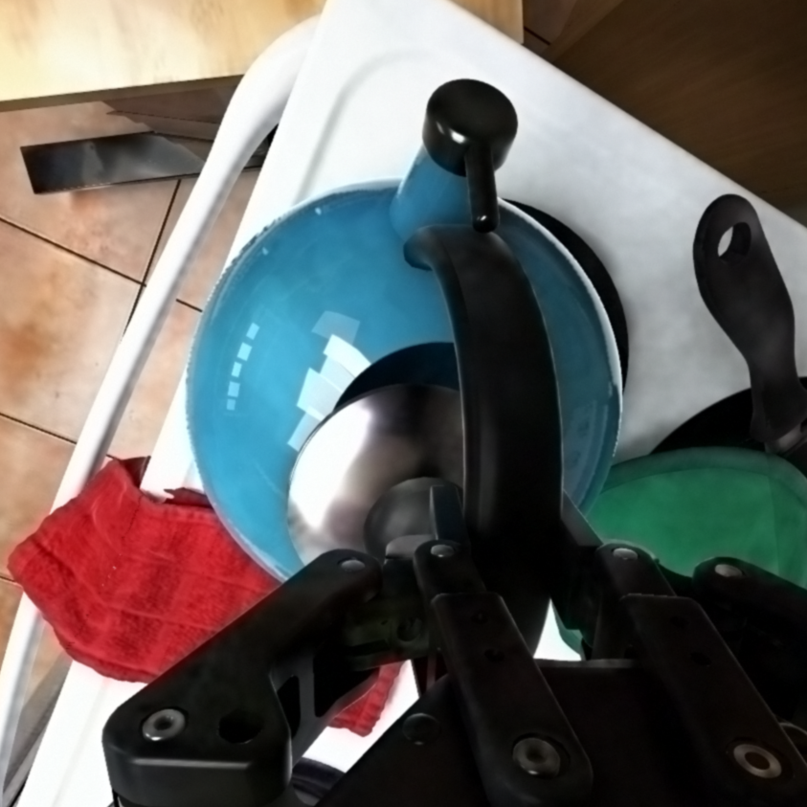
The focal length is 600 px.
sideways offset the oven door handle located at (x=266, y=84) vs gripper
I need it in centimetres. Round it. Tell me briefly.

Estimate: 10 centimeters to the left.

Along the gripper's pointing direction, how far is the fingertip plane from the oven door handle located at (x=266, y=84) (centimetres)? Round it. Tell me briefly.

Something like 24 centimeters.

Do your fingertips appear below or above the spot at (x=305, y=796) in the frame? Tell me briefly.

In the frame, the fingertips are above the spot at (x=305, y=796).

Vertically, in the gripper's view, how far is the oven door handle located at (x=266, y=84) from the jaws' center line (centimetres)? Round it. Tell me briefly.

Estimate: 16 centimeters up.

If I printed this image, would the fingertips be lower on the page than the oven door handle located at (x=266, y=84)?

Yes.

